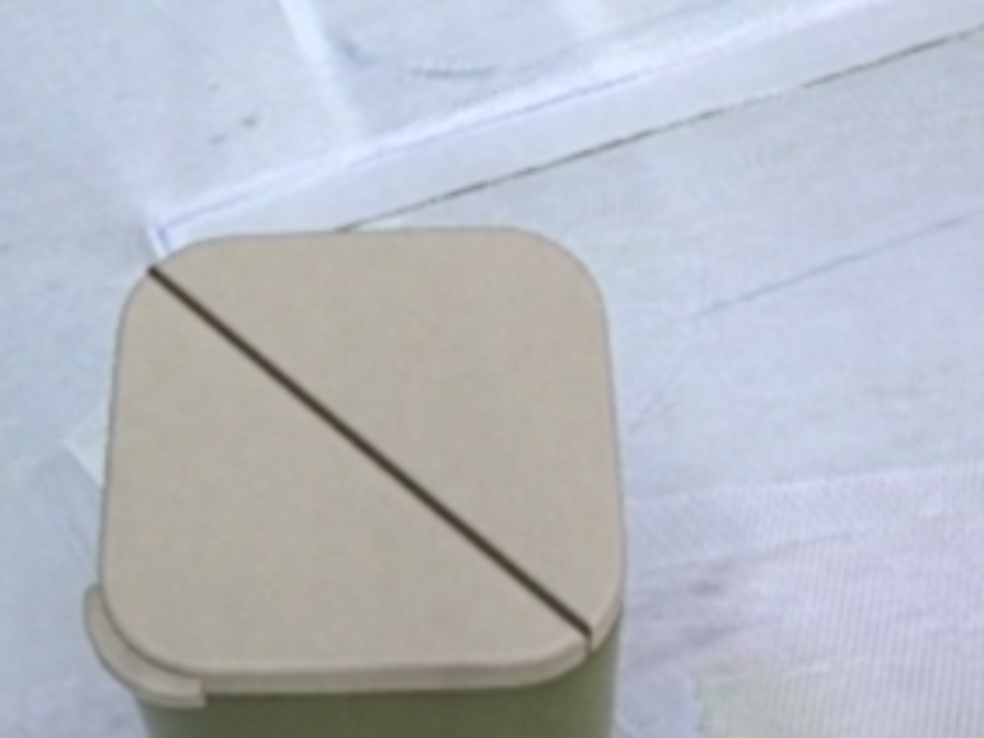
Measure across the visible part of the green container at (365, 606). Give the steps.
True size: about 5.9 cm
Edges: (84, 612), (622, 612)
Size in pixels = 622 - 84 = 538 px
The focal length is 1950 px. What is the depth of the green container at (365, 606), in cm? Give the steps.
Distance = focal length * true size / size in pixels = 1950 * 5.9 / 538 = 21.4 cm
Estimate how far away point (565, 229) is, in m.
0.39
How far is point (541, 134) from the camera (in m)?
0.41
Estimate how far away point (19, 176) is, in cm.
40.9
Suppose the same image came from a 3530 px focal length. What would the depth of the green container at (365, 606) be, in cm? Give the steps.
Distance = focal length * true size / size in pixels = 3530 * 5.9 / 538 = 38.7 cm
